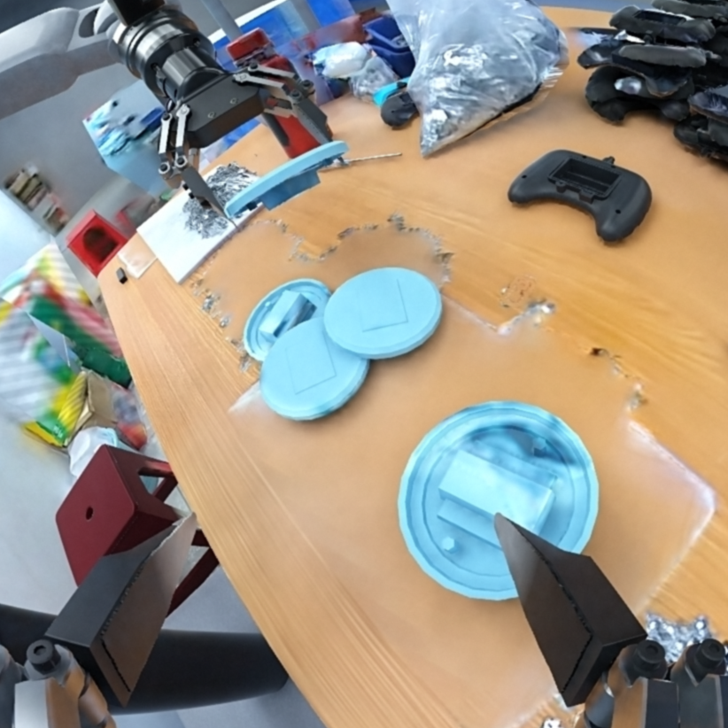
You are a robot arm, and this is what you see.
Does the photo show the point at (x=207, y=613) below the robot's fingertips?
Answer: yes
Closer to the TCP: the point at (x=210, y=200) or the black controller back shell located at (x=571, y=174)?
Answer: the point at (x=210, y=200)
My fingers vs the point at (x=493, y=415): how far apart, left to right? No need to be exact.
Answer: 7 cm right
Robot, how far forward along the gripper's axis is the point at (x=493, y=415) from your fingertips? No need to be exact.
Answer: about 8 cm
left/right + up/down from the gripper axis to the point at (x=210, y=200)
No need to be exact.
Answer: 9 cm left / 12 cm up
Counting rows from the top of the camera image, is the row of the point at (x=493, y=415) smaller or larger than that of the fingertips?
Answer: smaller
